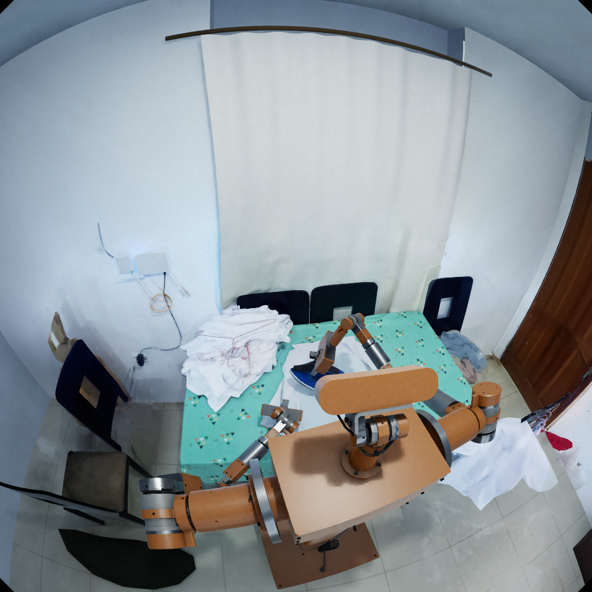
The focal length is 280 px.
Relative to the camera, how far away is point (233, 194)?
1181mm

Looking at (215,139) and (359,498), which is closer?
(359,498)

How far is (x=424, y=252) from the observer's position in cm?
150.4

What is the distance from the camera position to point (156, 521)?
1.075 ft

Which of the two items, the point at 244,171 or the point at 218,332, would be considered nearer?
the point at 244,171

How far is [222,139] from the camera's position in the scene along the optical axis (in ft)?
3.333

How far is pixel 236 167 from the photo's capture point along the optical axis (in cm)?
112.0

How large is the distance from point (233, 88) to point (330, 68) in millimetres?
417

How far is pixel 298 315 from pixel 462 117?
143.7 cm

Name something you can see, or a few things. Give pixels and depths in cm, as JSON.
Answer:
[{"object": "black chair", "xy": [440, 291], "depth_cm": 172.0}, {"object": "beige curtain", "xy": [302, 151], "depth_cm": 112.2}]

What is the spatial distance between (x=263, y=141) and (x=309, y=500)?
47.76 inches

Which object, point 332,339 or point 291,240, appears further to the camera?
point 291,240

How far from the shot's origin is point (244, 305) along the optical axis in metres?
1.545

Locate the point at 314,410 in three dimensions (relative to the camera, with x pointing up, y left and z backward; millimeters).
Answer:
(-509, -84, -1184)

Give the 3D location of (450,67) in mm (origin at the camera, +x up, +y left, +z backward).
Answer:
(1087, -737, -886)

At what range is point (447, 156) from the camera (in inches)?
46.61

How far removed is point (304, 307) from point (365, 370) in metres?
0.495

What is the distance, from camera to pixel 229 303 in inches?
60.70
